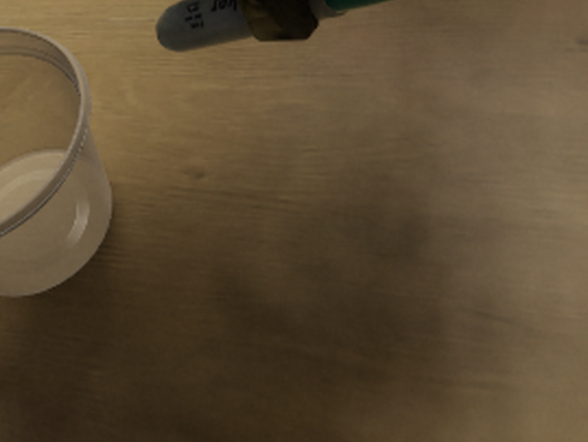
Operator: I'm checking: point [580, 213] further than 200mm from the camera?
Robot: yep
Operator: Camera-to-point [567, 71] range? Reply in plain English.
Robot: The camera is separated from point [567, 71] by 394mm.
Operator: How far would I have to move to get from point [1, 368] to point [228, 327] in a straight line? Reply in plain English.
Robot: Measured point to point, point [1, 368] and point [228, 327] are 106mm apart.
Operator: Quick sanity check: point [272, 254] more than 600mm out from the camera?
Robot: nope
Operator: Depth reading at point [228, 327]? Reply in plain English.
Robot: Looking through the camera, point [228, 327] is about 357mm away.
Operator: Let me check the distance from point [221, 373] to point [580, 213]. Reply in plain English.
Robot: A straight line from point [221, 373] to point [580, 213] would be 155mm long.
